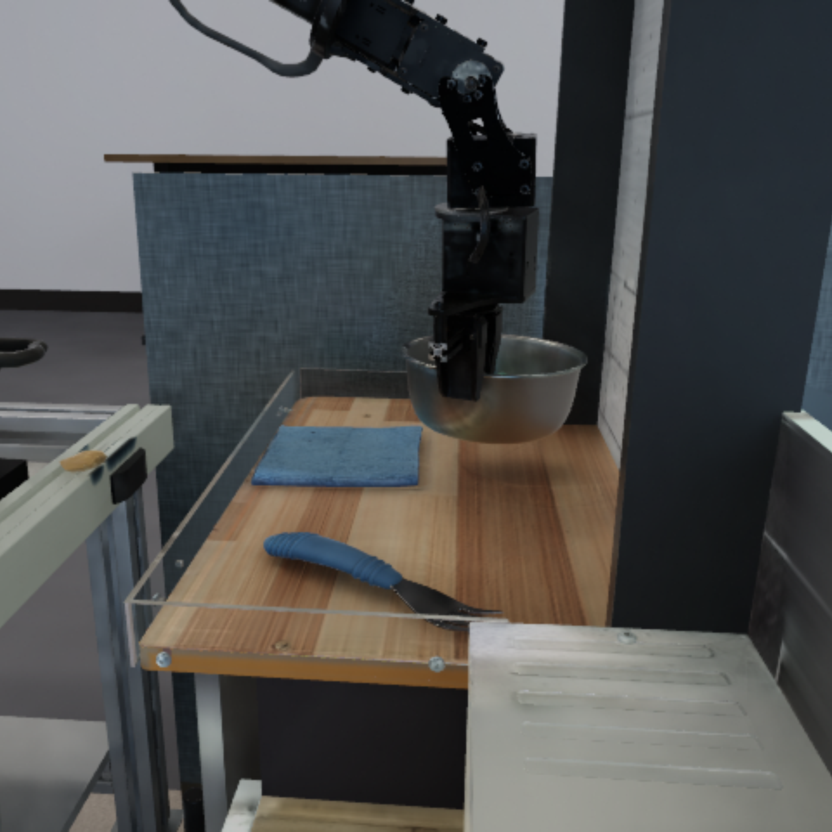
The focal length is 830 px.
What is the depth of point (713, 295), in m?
0.299
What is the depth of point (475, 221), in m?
0.432
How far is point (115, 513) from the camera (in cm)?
71.1
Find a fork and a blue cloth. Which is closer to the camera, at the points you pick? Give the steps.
Fork: at (356, 562), depth ≈ 40.9 cm
Blue cloth: at (338, 458), depth ≈ 56.7 cm
Comparison: 40.9 < 56.7
Closer: fork
